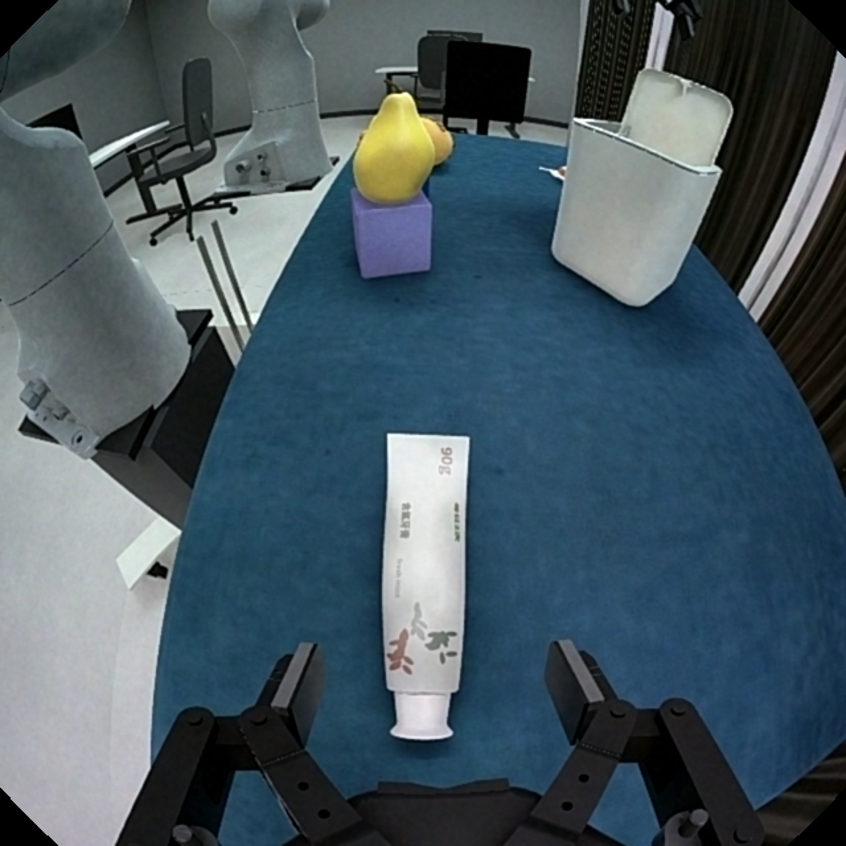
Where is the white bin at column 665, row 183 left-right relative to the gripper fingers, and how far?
Right 7.9 inches
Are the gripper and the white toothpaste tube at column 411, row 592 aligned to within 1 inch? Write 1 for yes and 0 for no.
1
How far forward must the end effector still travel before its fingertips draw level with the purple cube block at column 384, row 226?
8.5 inches
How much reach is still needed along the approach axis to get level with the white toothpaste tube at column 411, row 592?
2.0 inches
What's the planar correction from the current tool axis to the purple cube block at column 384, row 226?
Left 1.6 inches, up 9.9 inches
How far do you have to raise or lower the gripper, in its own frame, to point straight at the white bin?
Up 11.1 inches
